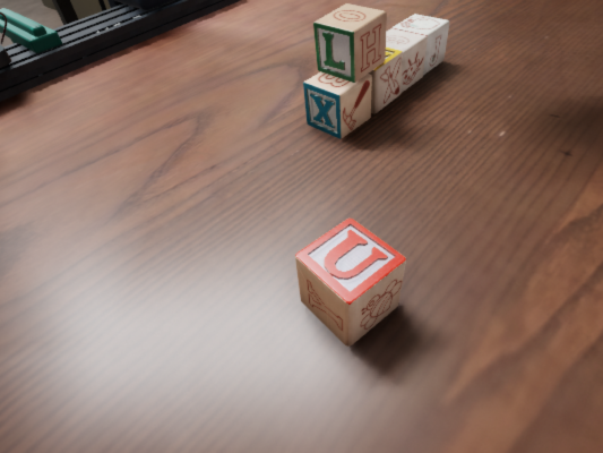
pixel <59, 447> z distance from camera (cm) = 14.1
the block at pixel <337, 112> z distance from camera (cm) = 24.2
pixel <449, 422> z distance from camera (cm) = 13.6
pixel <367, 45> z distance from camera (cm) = 23.1
